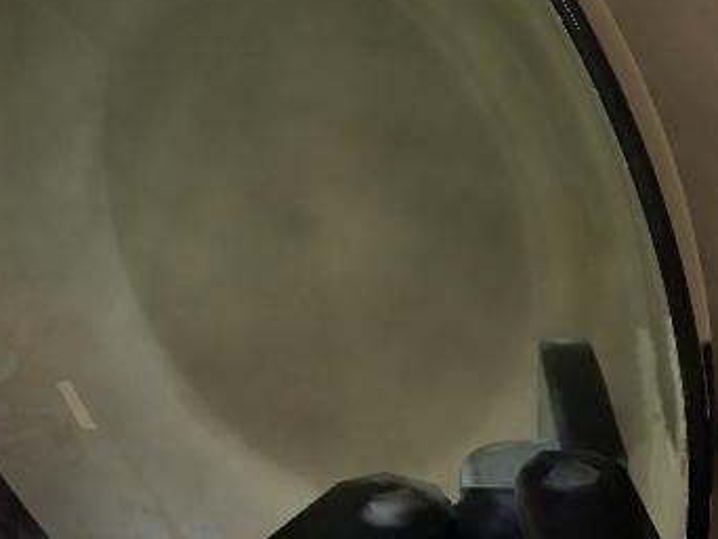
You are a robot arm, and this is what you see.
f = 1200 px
If you stretched a string from point (687, 244) straight to point (553, 240), how long would it be in centimetres? Tell me briefly.
Around 5.7 cm.
Camera-to-point (553, 240) range in centimetres? Tell me briefly.
Close to 18.8 cm.
What is the Euclidean distance between point (483, 208) and point (80, 103) in centimetres? Answer in a sentence.
It comes to 9.3 cm.
Say whether point (687, 244) sits closer to the lens than point (148, 412) does.
yes
What's the camera's distance to point (68, 214) in centimetres? Answer in a sentence.
The depth is 25.7 cm.
Work out how far point (148, 412) is from point (68, 214). Give it in centimetres. Answer in a sentence.
It comes to 4.5 cm.
How far away from the viewer does point (80, 103) sit in centimetres? Answer in a sentence.
Its depth is about 24.6 cm.
depth from camera for point (483, 208)
Give it in centimetres. Tell me briefly.
About 19.8 cm.
